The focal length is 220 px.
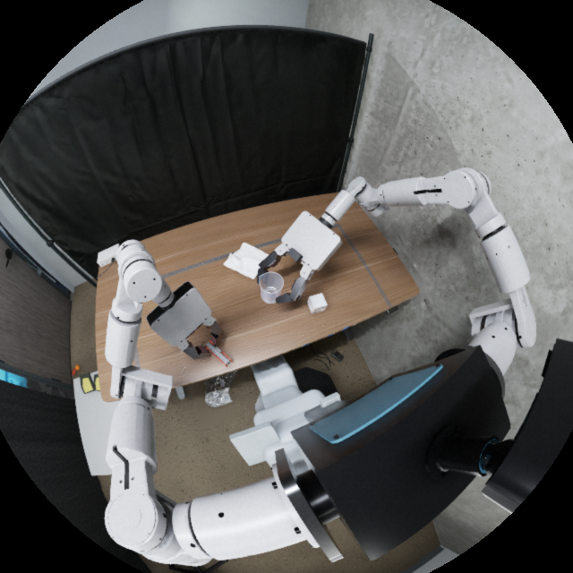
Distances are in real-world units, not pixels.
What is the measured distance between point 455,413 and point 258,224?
101.6 centimetres

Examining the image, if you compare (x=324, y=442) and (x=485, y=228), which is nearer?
(x=324, y=442)

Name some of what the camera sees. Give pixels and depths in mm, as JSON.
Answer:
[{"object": "white tissue", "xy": [240, 259], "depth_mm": 908}, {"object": "clear measuring cup", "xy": [270, 286], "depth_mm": 769}]

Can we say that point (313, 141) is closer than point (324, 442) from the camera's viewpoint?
No

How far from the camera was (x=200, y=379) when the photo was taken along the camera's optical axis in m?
0.67

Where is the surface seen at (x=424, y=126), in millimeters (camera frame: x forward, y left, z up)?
(580, -541, 625)

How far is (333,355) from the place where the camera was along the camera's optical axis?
162.8 centimetres

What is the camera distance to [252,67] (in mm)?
495

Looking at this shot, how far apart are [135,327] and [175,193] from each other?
698mm

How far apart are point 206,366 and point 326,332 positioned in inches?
17.64

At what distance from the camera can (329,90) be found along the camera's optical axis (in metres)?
0.67

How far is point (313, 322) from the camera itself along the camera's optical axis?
2.646 ft

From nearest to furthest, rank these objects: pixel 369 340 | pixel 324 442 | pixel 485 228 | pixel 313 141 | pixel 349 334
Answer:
pixel 324 442, pixel 485 228, pixel 313 141, pixel 369 340, pixel 349 334

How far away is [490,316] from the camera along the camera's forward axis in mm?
391

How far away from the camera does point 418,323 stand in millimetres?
996

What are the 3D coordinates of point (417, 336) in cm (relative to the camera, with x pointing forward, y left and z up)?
(102.0, -70.5, -26.7)

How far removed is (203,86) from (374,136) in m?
0.80

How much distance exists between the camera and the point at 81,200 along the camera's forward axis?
57.8 cm
